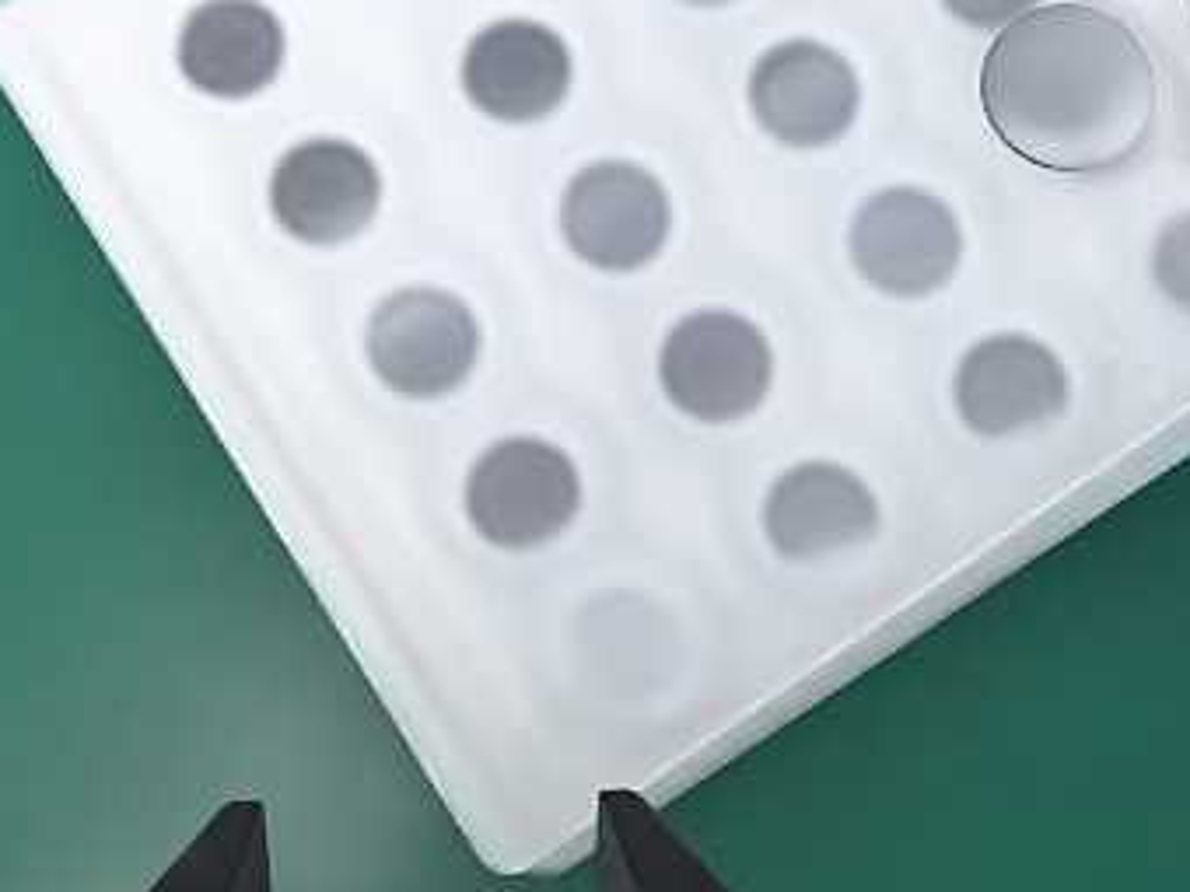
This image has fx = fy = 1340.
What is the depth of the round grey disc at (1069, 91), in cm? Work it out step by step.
Physical size ≈ 2.0 cm
Edge pixels: (1006, 28), (1126, 148)
Size in the image = √((1126 − 1006)² + (148 − 28)²) = 170 px
Depth = focal length × physical size / size in the image = 1340 × 2.0 / 170 = 15.8 cm
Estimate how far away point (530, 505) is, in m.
0.154
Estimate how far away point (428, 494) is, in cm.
15.4
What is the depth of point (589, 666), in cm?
15.2
